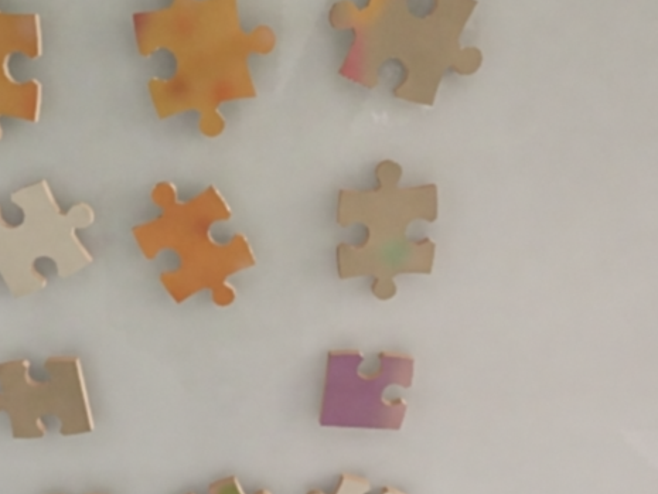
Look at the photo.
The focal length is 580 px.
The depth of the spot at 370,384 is 5 inches.
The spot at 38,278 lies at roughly 4 inches from the camera.
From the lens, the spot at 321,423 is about 5 inches away.
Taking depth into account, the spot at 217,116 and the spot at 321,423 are 3 inches apart.
